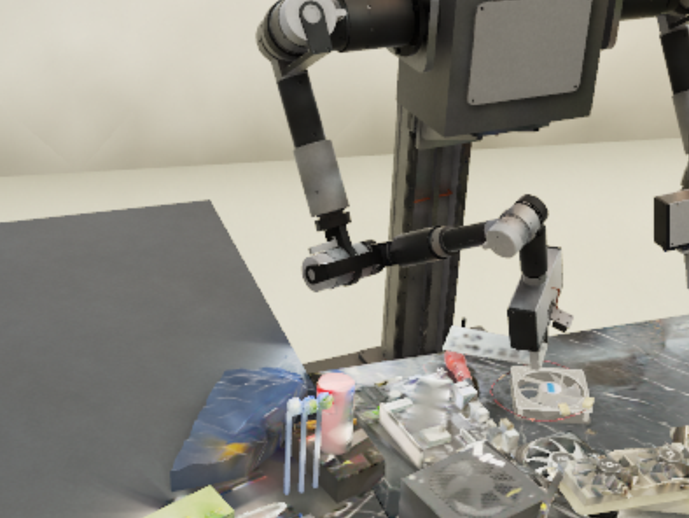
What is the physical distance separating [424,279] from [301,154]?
64.4cm

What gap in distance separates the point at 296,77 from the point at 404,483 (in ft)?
2.303

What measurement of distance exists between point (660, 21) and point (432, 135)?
0.476 meters

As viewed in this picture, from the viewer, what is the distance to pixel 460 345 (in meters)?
1.966

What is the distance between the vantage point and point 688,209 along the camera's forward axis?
1.969 meters

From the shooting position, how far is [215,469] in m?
1.719

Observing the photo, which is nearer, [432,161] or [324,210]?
[324,210]

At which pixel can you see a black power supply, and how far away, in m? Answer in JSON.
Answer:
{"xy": [474, 508], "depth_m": 1.572}

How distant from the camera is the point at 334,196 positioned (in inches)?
76.27

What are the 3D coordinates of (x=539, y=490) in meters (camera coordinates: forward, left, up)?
(1.609, -0.265, -0.315)

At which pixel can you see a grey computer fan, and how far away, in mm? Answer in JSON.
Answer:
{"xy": [527, 408], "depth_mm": 1889}

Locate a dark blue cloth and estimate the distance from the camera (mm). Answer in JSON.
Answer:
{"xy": [240, 398], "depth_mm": 1849}

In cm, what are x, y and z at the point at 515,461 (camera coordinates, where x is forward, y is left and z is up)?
(176.5, -25.4, -30.1)

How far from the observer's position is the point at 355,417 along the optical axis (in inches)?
74.16

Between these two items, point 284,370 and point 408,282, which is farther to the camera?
point 408,282

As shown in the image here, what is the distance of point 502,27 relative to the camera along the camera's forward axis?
1.966 metres

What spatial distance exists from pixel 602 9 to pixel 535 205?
0.502m

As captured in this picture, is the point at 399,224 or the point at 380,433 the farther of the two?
the point at 399,224

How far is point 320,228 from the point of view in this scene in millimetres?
1948

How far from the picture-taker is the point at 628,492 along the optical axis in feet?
5.254
